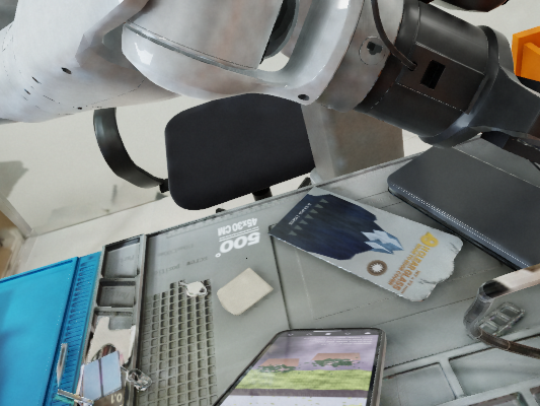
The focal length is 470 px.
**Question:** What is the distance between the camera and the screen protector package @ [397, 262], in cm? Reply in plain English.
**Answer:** The photo places the screen protector package @ [397, 262] at a depth of 38.5 centimeters.

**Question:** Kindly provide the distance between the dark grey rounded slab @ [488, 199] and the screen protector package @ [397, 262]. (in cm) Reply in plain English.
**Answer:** As the crow flies, the dark grey rounded slab @ [488, 199] to the screen protector package @ [397, 262] is 9.4 centimeters.

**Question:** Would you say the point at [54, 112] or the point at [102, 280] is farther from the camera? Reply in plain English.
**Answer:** Between the point at [54, 112] and the point at [102, 280], the object deeper in the scene is the point at [102, 280].

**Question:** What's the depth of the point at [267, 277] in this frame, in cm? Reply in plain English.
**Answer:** The estimated depth of the point at [267, 277] from the camera is 41.4 centimeters.

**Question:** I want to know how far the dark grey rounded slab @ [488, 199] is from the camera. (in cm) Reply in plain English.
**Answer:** The camera's distance to the dark grey rounded slab @ [488, 199] comes out to 39.3 centimeters.

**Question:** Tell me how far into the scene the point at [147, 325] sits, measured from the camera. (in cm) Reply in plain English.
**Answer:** The estimated depth of the point at [147, 325] from the camera is 40.9 centimeters.

